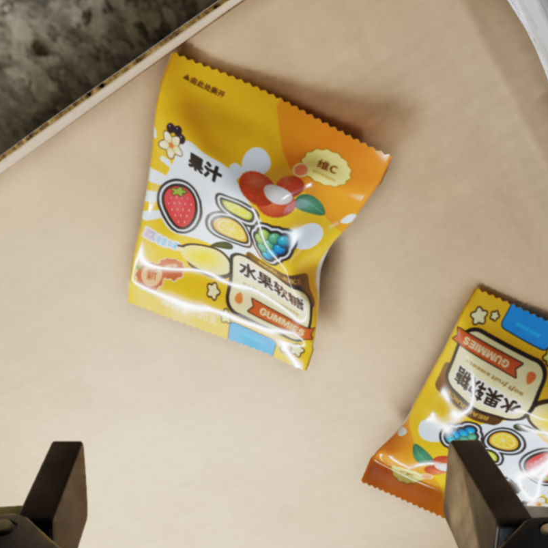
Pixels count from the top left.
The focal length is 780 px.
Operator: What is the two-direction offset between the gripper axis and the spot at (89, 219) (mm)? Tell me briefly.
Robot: Move 70 millimetres to the left and 35 millimetres up.
